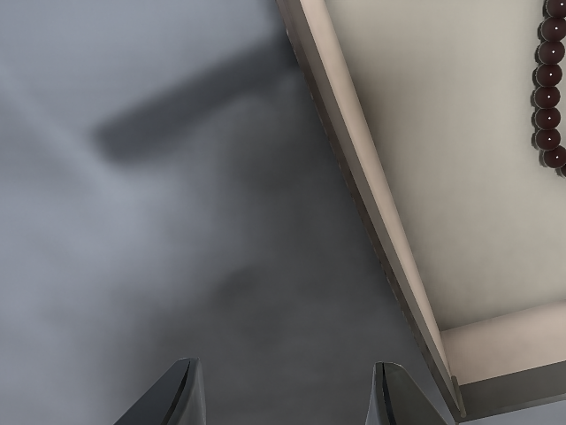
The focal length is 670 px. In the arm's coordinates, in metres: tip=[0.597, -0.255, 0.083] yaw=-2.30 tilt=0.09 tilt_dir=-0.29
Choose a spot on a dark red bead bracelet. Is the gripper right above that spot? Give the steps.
Dark red bead bracelet: pixel (556, 49)
Going straight down, the gripper lands at: (305, 187)
Error right in the image ≈ 0.054 m
Error up in the image ≈ 0.037 m
Image right, in the arm's axes = (cos(yaw), sin(yaw)) = (cos(-2.30), sin(-2.30)) = (-0.666, -0.746)
Image up, in the arm's axes = (-sin(yaw), cos(yaw)) = (0.746, -0.666)
Move = error right × image right + error up × image up = 0.054 × (-0.666, -0.746) + 0.037 × (0.746, -0.666) = (-0.008, -0.065) m
New position = tip + move = (0.597, -0.255) + (-0.008, -0.065) = (0.589, -0.320) m
Distance to move = √((-0.008)² + (-0.065)²) = 0.065 m
Lined up (within 0.02 m)? 0.065 ≥ 0.02, so no
